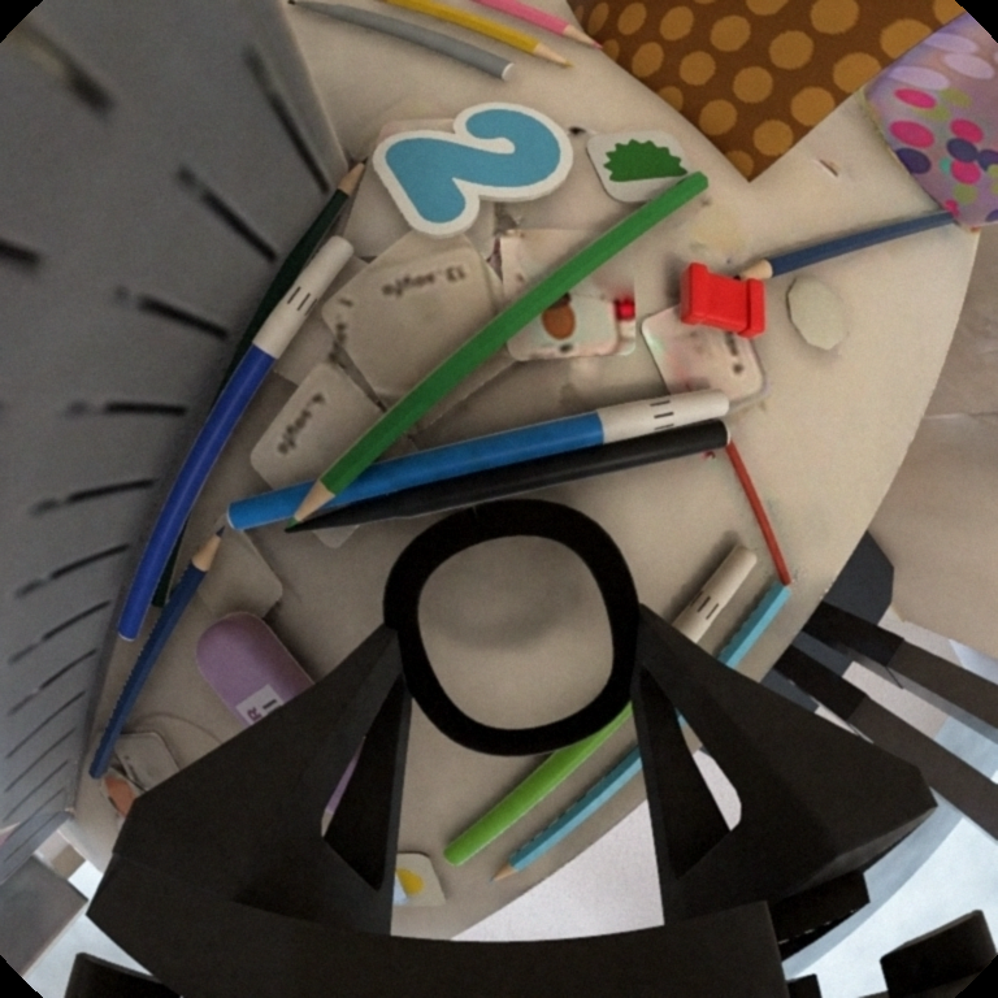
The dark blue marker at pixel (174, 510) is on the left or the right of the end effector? left
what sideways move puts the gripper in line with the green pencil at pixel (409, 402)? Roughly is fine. left: 0.03 metres
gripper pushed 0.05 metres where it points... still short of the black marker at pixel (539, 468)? no
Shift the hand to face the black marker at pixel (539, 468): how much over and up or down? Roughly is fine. right: 0.01 metres; up: 0.03 metres
